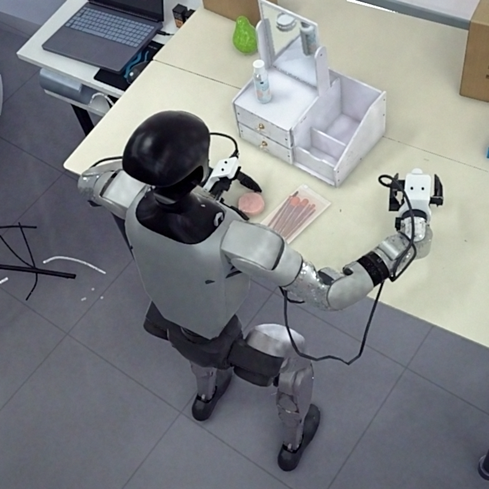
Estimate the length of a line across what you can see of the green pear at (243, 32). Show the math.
Actual span ~ 9.0 cm
Edges: (241, 16), (246, 53)
Span in the image = sqrt((246 - 241)**2 + (53 - 16)**2) = 37 px
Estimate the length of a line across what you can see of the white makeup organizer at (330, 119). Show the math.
Actual span ~ 25.6 cm
Edges: (276, 156), (327, 55)
Span in the image = sqrt((327 - 276)**2 + (156 - 55)**2) = 113 px
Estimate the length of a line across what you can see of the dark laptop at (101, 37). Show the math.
Actual span ~ 32.8 cm
Edges: (49, 37), (153, 37)
Span in the image = 153 - 49 = 104 px
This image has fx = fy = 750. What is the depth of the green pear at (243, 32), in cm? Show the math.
Depth = focal length * actual span / span in the image = 750 * 9.0 / 37 = 182.4 cm
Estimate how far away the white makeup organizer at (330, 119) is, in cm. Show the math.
Depth = focal length * actual span / span in the image = 750 * 25.6 / 113 = 169.9 cm
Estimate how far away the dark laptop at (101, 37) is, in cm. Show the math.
Depth = focal length * actual span / span in the image = 750 * 32.8 / 104 = 236.5 cm
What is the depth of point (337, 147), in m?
1.634
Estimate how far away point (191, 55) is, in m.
1.930
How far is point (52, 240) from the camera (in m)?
2.651
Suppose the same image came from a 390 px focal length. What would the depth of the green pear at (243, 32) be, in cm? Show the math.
Depth = focal length * actual span / span in the image = 390 * 9.0 / 37 = 94.9 cm
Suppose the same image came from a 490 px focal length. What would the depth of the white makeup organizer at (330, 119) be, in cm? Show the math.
Depth = focal length * actual span / span in the image = 490 * 25.6 / 113 = 111.0 cm
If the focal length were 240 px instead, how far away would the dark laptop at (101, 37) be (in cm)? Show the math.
Depth = focal length * actual span / span in the image = 240 * 32.8 / 104 = 75.7 cm
